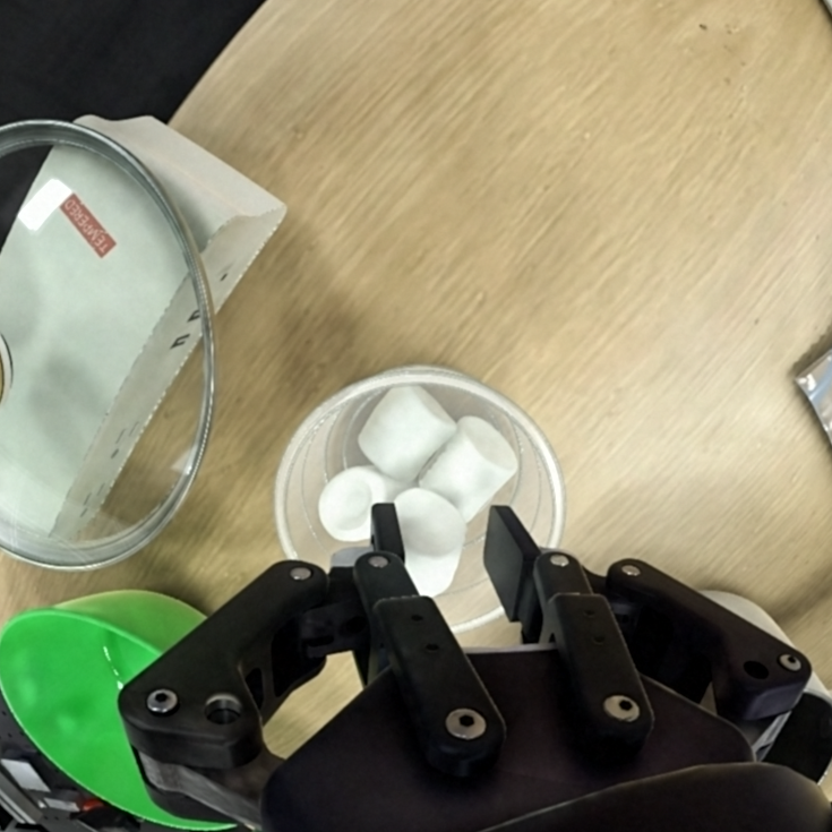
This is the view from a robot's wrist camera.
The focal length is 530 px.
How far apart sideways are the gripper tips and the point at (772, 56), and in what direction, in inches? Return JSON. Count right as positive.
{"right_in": 6.2}
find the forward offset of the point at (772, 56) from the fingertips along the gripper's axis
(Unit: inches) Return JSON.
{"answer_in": 1.0}
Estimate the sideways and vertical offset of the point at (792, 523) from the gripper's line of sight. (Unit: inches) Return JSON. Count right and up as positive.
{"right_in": 7.6, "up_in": -0.7}
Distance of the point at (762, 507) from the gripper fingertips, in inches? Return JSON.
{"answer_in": 6.7}
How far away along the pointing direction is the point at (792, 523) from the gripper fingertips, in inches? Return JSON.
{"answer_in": 1.0}
